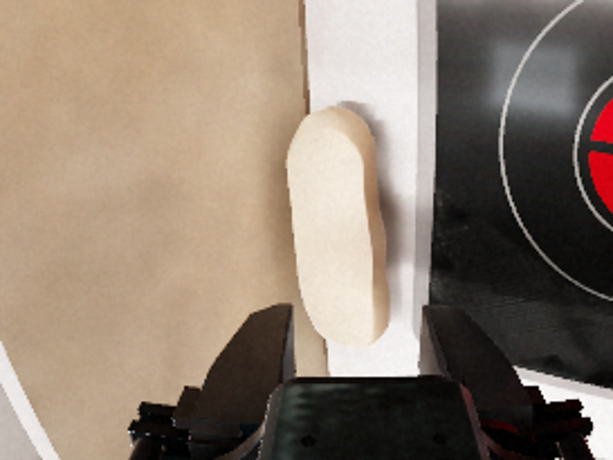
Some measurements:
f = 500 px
**how far away is the tan bread roll near <326, 167> from the point at <223, 12>**
0.060 m.

**Can you tell how far the tan bread roll near <326, 167> is from the camera?**
0.165 m.

**Of the point at <151, 337> and the point at <25, 313>, which one is farther from the camera?**
The point at <151, 337>.

